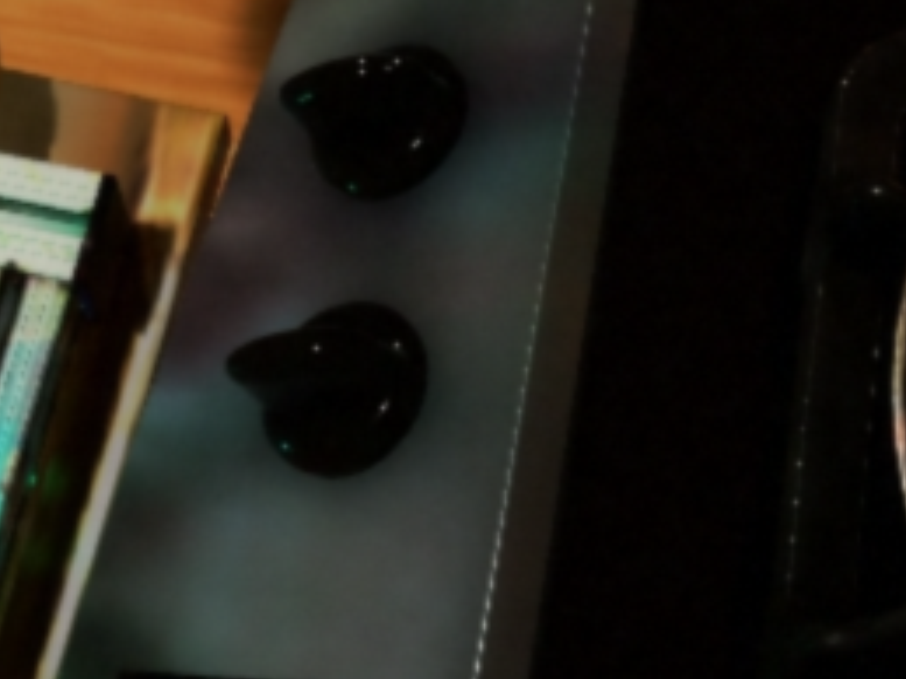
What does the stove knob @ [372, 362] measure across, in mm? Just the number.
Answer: 47
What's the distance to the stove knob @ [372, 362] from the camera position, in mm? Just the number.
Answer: 451
